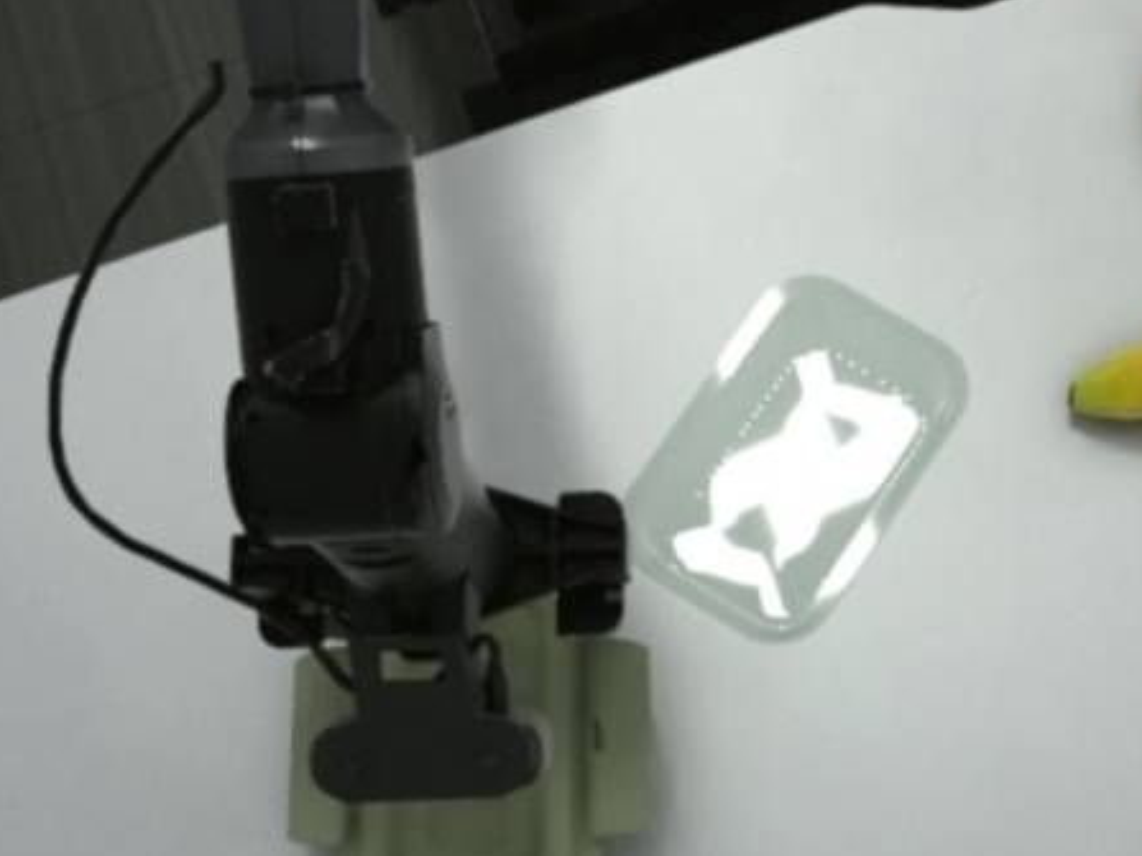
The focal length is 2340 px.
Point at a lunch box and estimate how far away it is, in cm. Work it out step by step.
Pixel: (762, 450)
Edge pixels: (693, 605), (888, 311)
Size in pixels = sqrt((888 - 693)^2 + (605 - 311)^2) = 353 px
Real size ≈ 15.0 cm
Distance = focal length * real size / size in pixels = 2340 * 15.0 / 353 = 99.4 cm
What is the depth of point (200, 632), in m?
0.986
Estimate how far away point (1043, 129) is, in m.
1.064
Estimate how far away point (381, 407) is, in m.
0.693
